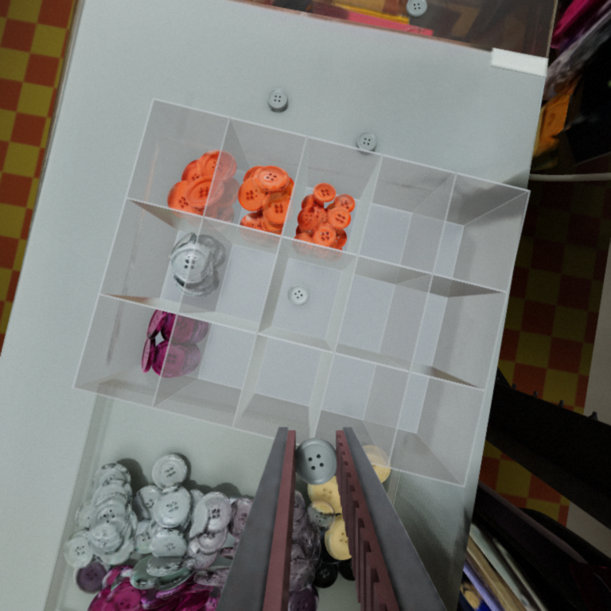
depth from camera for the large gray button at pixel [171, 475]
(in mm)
about 143 millimeters
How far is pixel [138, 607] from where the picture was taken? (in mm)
about 130 millimeters
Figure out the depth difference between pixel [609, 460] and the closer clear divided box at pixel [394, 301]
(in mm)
about 180 millimeters
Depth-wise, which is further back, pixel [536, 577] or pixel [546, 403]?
pixel [536, 577]
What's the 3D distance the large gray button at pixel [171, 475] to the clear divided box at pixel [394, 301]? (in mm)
about 224 millimeters
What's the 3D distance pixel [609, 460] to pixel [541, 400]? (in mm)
about 154 millimeters
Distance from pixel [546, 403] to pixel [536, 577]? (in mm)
about 673 millimeters
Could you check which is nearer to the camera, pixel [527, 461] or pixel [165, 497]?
pixel [165, 497]
